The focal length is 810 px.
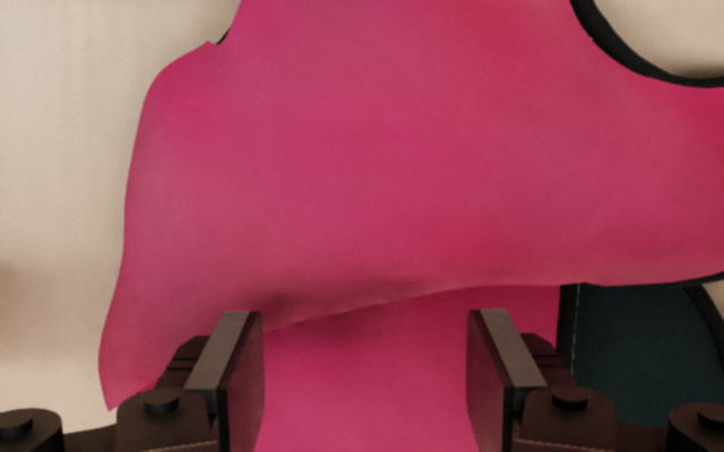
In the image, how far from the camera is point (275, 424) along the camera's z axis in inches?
7.43

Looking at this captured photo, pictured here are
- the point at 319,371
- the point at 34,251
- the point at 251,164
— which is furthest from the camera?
the point at 34,251

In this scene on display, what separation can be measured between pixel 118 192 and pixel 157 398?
10.2cm

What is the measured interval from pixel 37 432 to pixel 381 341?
9.4 cm

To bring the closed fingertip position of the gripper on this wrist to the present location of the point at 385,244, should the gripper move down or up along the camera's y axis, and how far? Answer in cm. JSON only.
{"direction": "up", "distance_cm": 2.3}

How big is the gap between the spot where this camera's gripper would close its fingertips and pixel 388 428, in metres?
0.046

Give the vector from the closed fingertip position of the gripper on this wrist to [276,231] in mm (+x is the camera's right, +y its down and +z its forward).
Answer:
(-18, -26, 10)

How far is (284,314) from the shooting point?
16.6cm

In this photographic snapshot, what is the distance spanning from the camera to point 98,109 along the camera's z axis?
0.650ft

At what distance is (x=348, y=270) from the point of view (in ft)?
0.540

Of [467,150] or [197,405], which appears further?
[467,150]

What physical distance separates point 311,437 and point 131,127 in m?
0.087

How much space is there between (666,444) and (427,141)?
3.09 inches

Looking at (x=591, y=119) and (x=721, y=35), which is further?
(x=721, y=35)

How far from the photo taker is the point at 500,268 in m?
0.168

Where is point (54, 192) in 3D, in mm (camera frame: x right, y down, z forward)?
(-77, -8, 203)

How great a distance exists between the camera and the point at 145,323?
0.544ft

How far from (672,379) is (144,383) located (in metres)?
0.135

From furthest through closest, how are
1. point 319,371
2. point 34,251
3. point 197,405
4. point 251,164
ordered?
point 34,251
point 319,371
point 251,164
point 197,405

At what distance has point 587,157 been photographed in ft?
0.545

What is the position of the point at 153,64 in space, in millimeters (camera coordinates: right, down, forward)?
(-50, -39, 196)

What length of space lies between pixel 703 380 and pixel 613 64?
0.308 ft

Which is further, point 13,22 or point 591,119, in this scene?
point 13,22

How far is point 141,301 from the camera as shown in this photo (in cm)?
16.6

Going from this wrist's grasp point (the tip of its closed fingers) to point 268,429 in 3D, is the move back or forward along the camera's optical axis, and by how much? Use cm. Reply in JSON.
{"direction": "forward", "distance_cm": 3.5}

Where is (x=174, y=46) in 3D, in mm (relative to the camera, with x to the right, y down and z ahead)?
(-45, -43, 194)

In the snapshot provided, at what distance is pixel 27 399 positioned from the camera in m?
0.217
